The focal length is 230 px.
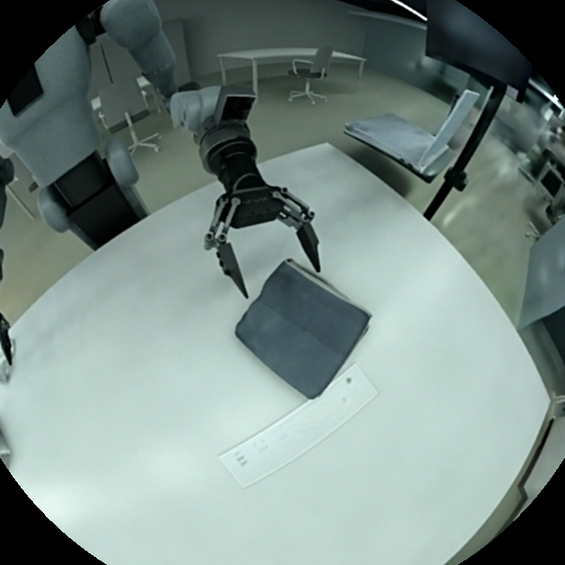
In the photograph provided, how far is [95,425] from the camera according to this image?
284 mm

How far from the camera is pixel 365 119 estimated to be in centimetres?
56.2

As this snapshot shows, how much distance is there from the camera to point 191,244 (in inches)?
18.84

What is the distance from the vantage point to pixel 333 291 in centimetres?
37.6

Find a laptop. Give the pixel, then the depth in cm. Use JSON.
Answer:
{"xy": [374, 128], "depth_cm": 53.2}

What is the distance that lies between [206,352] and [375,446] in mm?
343

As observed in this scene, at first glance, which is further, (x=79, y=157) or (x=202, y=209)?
(x=202, y=209)

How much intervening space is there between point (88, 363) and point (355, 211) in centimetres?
72.1

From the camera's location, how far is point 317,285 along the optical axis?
383 millimetres

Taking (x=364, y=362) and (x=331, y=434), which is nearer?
(x=331, y=434)

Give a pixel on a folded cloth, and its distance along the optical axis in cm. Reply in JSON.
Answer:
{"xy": [322, 337], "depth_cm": 33.7}

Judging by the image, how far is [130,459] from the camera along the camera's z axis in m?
0.266

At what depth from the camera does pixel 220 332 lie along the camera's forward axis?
1.287 ft

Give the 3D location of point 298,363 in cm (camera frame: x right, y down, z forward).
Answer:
(2.3, 12.1, 32.5)

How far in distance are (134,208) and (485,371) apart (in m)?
0.989

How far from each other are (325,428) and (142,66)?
0.826m

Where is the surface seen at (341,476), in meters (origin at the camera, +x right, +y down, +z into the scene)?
(0.099, 0.326, 0.278)

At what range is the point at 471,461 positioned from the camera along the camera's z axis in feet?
0.846

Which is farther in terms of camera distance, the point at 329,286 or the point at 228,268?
the point at 329,286
